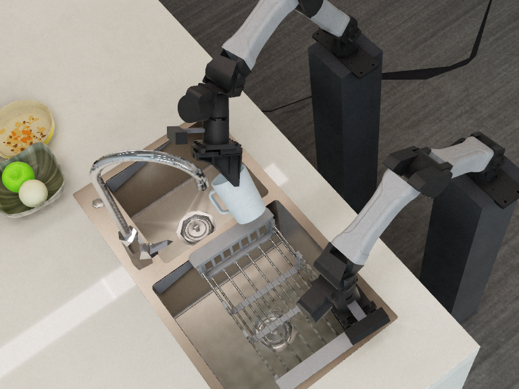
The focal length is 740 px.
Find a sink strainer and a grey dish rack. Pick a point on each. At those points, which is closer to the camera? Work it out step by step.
Sink strainer: at (201, 227), depth ≈ 200.1 cm
Grey dish rack: at (338, 344), depth ≈ 158.1 cm
Compare the depths: 158.1 < 200.1
Closer to the camera: grey dish rack
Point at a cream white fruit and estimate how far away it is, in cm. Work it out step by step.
Position in the image: (32, 196)
Edge pixels: (18, 193), (47, 193)
Apparent size = 47 − 18 = 29 px
True size ≈ 6.8 cm
Distance from the camera = focal length × true size / apparent size = 740 × 6.8 / 29 = 173.5 cm
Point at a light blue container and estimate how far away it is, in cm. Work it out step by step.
Position in the image: (242, 204)
Edge pixels: (215, 207), (256, 187)
Apparent size = √((256 − 215)² + (207 − 187)²) = 46 px
True size ≈ 10.9 cm
Distance from the camera = focal length × true size / apparent size = 740 × 10.9 / 46 = 175.3 cm
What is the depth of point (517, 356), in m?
2.327
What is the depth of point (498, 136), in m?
2.749
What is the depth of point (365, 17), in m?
3.124
